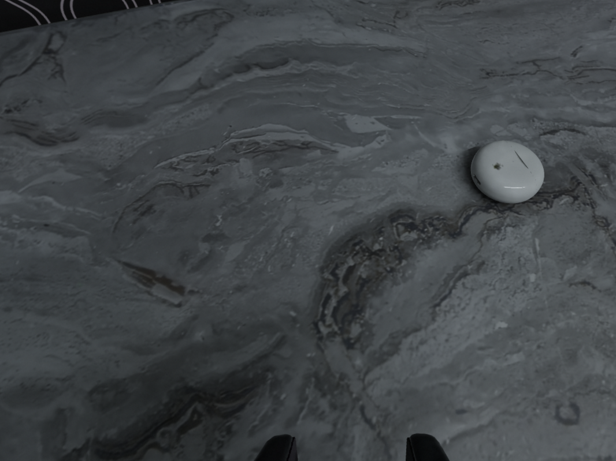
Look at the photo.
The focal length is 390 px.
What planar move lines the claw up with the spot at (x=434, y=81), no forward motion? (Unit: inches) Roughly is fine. 3 inches to the right and 3 inches up, then it's aligned.
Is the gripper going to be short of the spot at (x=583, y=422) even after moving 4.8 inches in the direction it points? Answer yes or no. no
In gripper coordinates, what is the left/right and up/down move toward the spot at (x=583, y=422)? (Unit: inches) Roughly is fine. To line the gripper up with the spot at (x=583, y=422) in its own frame, it should move 5 inches to the right and 3 inches down.
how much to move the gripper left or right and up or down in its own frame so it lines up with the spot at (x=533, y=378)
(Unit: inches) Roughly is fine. To center the spot at (x=533, y=378) on the tool axis, the gripper moves 4 inches to the right and 3 inches down.
